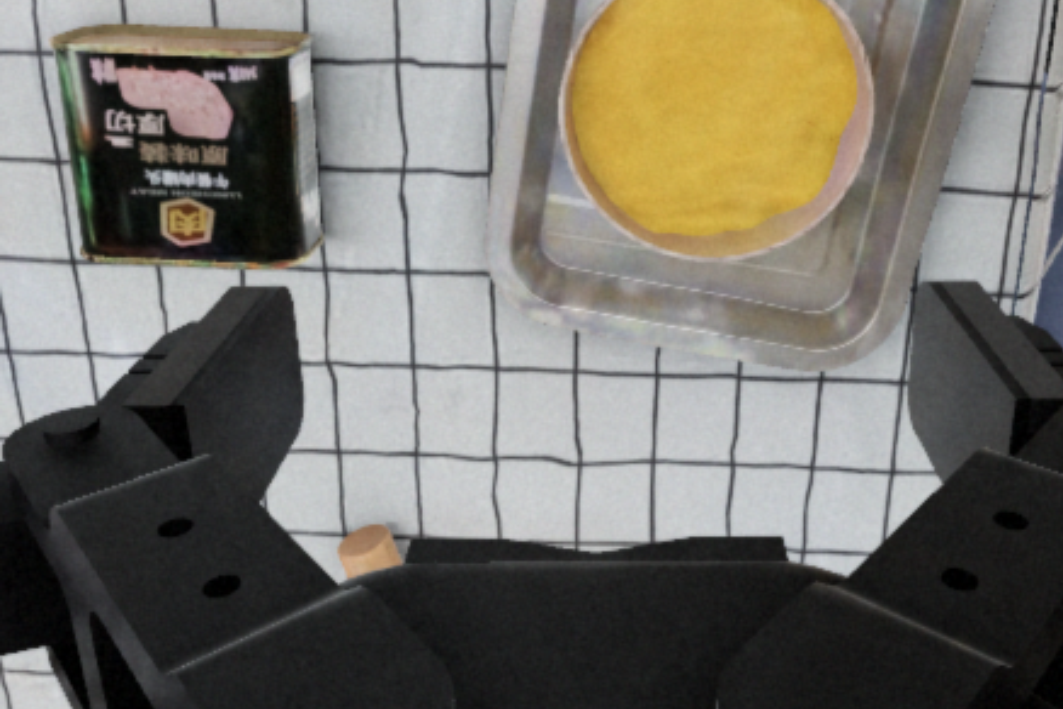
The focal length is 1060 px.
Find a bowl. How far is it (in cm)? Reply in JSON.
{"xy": [855, 132], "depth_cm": 40.3}
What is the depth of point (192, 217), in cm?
42.0
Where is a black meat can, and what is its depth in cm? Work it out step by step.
Position in the image: (144, 166)
Edge pixels: (68, 155), (314, 137)
Size in pixels = √((314 − 68)² + (155 − 137)²) = 247 px
Real size ≈ 9.3 cm
Depth = focal length × real size ÷ size in pixels = 1060 × 9.3 ÷ 247 = 39.9 cm
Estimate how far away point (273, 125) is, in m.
0.409
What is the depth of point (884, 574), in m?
0.073
